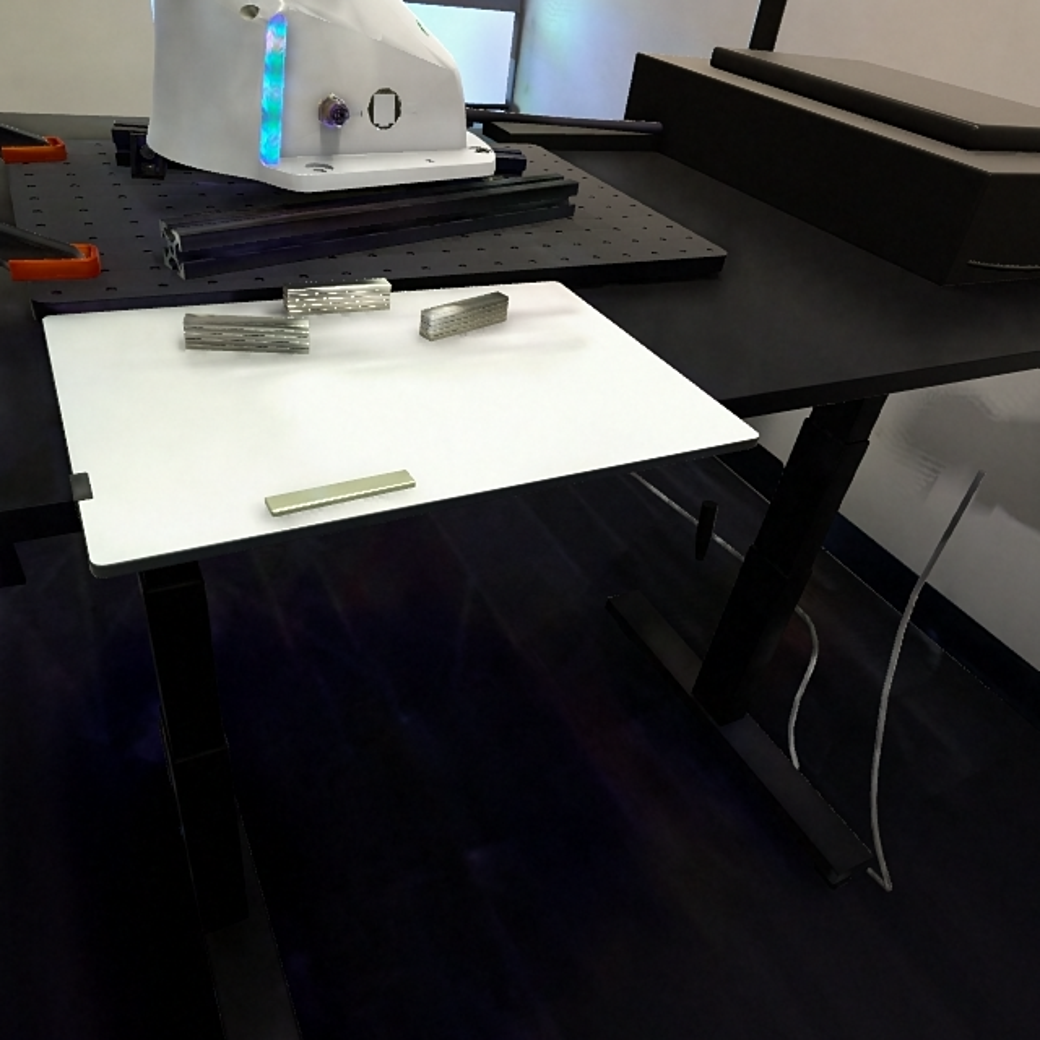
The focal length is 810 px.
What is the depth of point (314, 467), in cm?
33.2
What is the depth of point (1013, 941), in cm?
116.8
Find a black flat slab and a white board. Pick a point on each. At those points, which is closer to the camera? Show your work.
Black flat slab: pixel (974, 127), depth: about 66.7 cm
White board: pixel (550, 403), depth: about 40.3 cm
Compare the depths: 40.3 < 66.7
Closer: white board
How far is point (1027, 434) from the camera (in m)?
1.41
